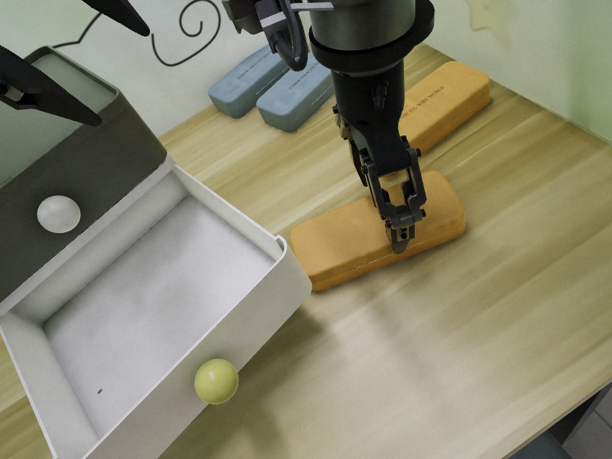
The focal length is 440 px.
Operator: What's the distance from my viewpoint to the spot at pixel column 51, row 267 in m? Digits only.
Robot: 0.369
Operator: Identify the one closer to the camera: the spot at pixel column 316, row 107 or the spot at pixel column 259, row 450.
Robot: spot at pixel column 259, row 450
Operator: please estimate depth for the spot at pixel column 197, row 126
Give it in m. Digits only.
Robot: 0.668
Operator: Who's farther from the camera here, the spot at pixel column 548, row 434 or the spot at pixel column 208, row 271?
Robot: spot at pixel column 548, row 434
Operator: i need the depth for the spot at pixel column 33, row 101
Give it in m. Digits only.
Robot: 0.224
Operator: How far is the spot at pixel column 208, row 271 away from the spot at pixel column 33, row 101 in m? Digits only.
Robot: 0.205
Operator: Could you tell me how far apart the spot at pixel column 259, row 450 and the spot at pixel column 316, row 107 really are in m? Digits only.
Robot: 0.421
